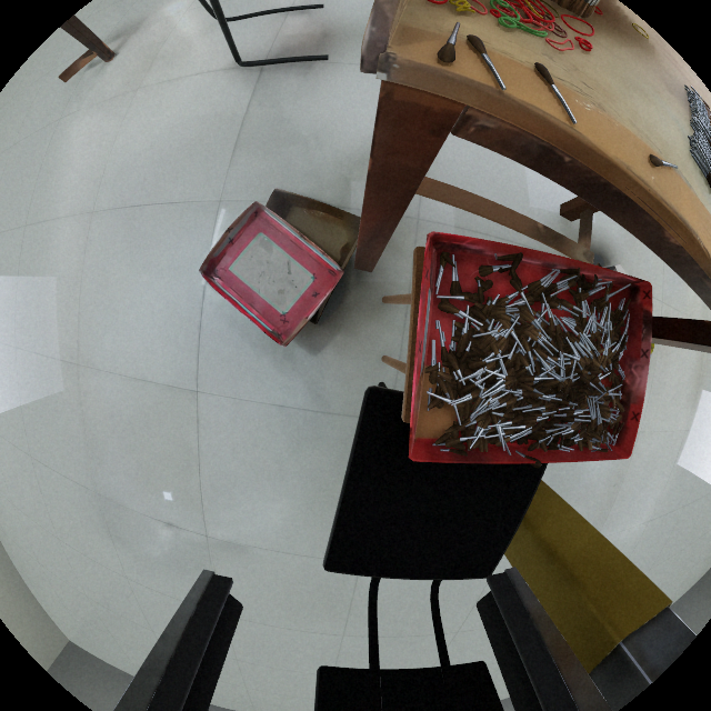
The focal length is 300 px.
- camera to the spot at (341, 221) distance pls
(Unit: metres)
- It's roughly 0.799 metres from the lens.
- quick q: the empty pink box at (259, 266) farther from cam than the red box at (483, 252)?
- yep
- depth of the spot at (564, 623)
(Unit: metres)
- About 0.310 metres.
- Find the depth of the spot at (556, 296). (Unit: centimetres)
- The spot at (556, 296) sits about 31.0 centimetres away.
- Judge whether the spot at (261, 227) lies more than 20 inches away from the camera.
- yep
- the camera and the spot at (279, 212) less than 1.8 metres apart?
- yep
